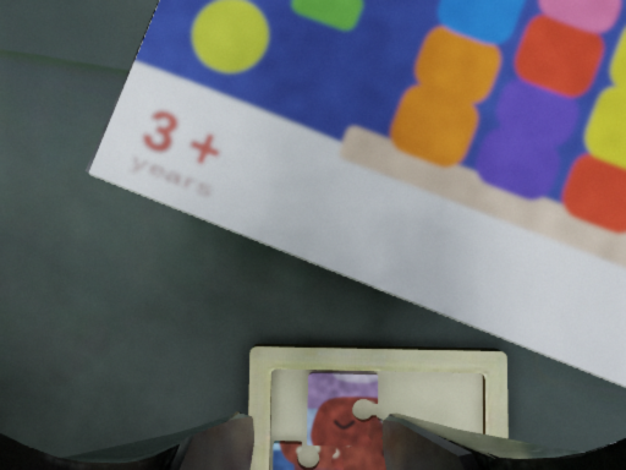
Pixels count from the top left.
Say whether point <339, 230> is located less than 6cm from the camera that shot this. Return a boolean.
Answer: False
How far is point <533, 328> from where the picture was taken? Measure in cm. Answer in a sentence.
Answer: Relative to the camera, point <533, 328> sits at a depth of 8.6cm.
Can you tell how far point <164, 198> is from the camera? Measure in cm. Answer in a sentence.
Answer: The camera is separated from point <164, 198> by 8.9cm.
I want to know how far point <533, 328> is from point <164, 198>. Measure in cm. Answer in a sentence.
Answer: In the real scene, point <533, 328> and point <164, 198> are separated by 10.5cm, point to point.
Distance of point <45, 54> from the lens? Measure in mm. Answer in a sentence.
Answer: Seen from the camera, point <45, 54> lies at a depth of 151mm.
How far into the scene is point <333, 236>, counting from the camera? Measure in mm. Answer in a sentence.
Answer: Seen from the camera, point <333, 236> lies at a depth of 88mm.
